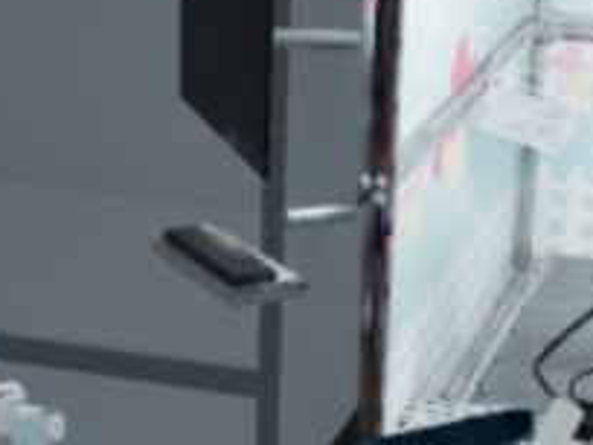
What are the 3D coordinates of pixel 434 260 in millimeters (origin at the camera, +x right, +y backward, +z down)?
(204, -2960, 56)

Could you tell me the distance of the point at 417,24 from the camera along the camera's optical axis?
8.882 ft

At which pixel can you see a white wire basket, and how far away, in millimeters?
[498,85], 3088 millimeters

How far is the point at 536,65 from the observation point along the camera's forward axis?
346.9cm

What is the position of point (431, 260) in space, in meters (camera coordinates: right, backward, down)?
(0.199, -2.941, 0.055)

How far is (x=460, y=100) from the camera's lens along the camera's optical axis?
2878 millimetres

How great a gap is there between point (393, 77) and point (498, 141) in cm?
90.9

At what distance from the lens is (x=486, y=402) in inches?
114.28

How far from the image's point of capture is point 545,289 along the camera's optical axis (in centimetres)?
337.4

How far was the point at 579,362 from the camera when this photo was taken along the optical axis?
306.4 centimetres

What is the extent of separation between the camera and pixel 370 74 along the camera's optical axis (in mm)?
2499

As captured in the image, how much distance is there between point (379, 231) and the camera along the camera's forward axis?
8.324 ft
